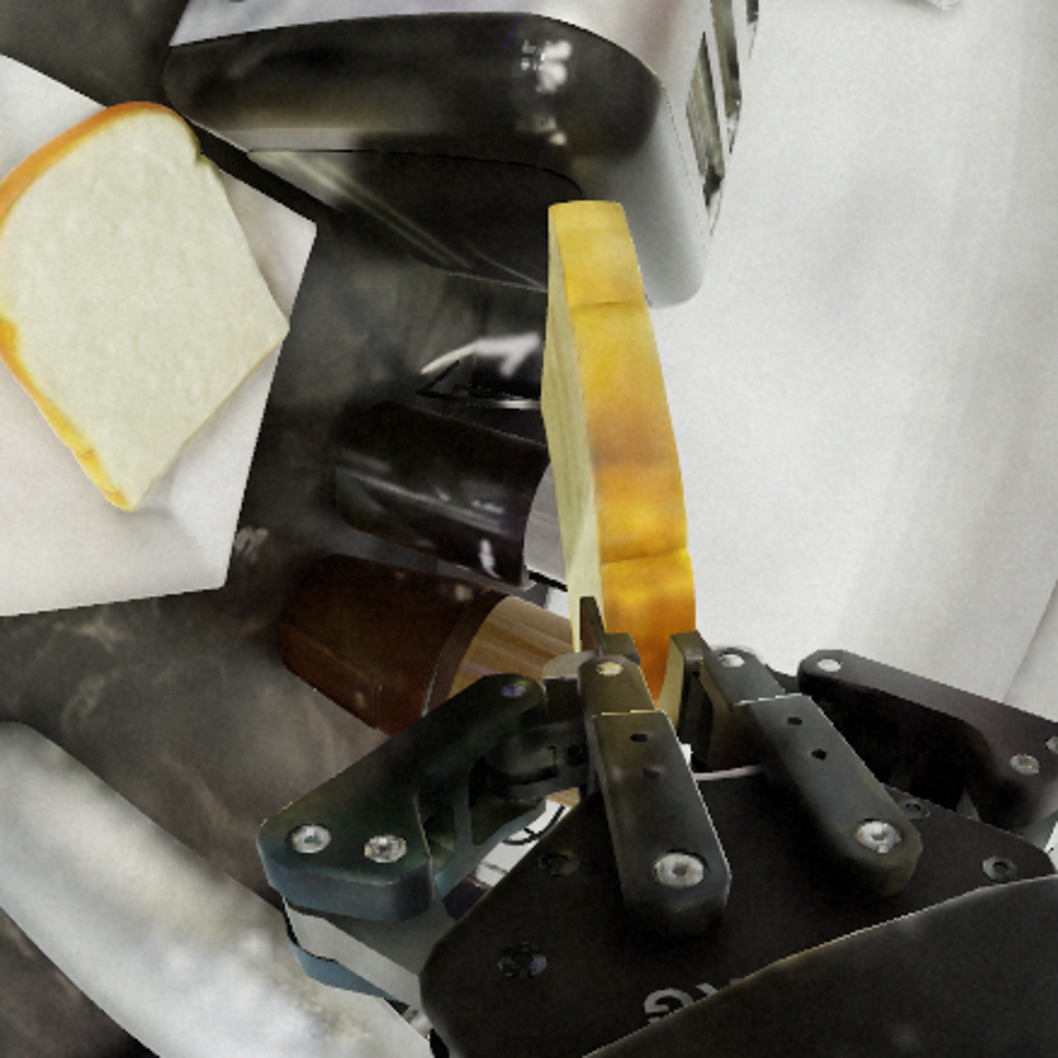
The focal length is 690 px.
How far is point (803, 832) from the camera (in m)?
0.076
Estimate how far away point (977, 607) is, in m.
0.447
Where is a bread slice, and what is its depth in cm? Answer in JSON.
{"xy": [617, 404], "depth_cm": 15.5}
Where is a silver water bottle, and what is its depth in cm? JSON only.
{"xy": [184, 965], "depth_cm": 15.2}
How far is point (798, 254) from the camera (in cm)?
45.2
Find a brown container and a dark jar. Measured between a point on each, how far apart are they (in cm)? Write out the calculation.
Brown container: at (387, 670), depth ≈ 36.4 cm
Dark jar: at (450, 515), depth ≈ 38.8 cm
Offset across the image ≈ 9.0 cm
Depth offset = 38.8 − 36.4 = 2.4 cm
Distance = √(offset across the image² + depth offset²) = √(9.0² + 2.4²) = 9.3 cm
